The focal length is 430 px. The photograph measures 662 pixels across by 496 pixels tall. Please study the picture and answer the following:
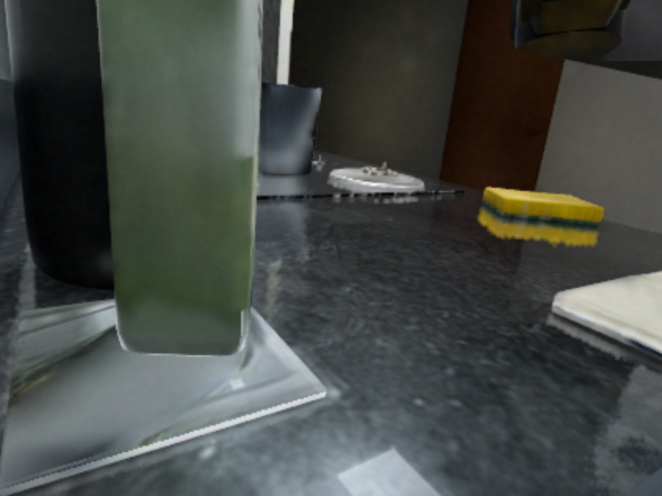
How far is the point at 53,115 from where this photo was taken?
0.186 m

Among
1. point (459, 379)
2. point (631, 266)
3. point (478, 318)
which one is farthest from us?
point (631, 266)

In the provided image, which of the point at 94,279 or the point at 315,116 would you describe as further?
the point at 315,116

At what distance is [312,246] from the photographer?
1.023ft

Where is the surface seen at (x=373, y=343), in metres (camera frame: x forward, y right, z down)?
(0.188, 0.018, 0.041)

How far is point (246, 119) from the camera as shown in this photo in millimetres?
132

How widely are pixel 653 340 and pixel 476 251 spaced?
147 millimetres

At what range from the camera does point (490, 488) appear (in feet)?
0.391

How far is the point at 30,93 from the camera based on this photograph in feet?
0.618

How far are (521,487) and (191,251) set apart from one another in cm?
12.0

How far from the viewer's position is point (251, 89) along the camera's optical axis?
0.131 metres

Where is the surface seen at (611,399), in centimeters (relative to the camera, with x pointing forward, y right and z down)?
(16.4, 10.6, 5.7)

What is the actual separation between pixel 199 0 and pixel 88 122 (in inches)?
3.77

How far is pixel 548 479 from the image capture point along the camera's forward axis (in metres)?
0.124

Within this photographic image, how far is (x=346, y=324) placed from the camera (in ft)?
0.663

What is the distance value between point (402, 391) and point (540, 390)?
55 millimetres

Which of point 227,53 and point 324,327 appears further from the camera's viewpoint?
point 324,327

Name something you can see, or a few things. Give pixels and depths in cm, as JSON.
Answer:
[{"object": "steel burner", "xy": [379, 176], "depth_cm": 58.8}, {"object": "black glass cooktop", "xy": [271, 191], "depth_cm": 46.9}, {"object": "square tray", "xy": [71, 424], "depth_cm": 12.2}, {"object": "green olive oil bottle", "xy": [190, 63], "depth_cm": 12.4}]
